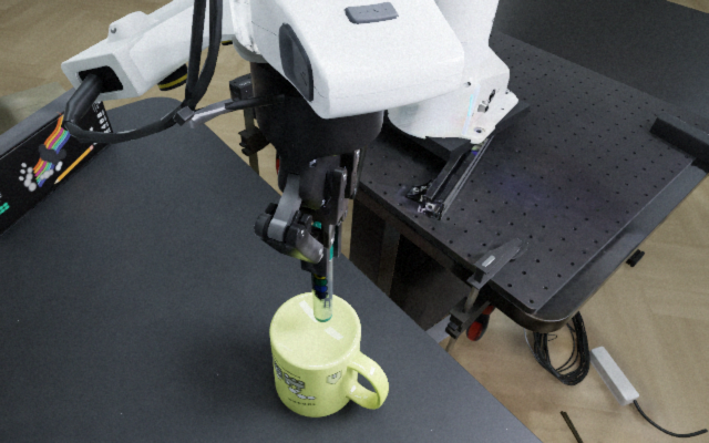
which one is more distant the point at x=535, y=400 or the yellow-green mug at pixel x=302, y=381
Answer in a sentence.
The point at x=535, y=400 sits farther back.
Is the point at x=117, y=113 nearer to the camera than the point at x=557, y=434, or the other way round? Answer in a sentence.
The nearer one is the point at x=117, y=113.
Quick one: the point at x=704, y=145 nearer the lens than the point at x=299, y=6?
No.
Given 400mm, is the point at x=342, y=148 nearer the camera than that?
Yes.
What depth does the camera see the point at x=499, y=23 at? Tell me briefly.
Approximately 1165mm.
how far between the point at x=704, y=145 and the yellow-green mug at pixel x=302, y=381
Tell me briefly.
Just about 726mm.
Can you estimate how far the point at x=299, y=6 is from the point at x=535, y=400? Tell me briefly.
Straight line: 1352mm.
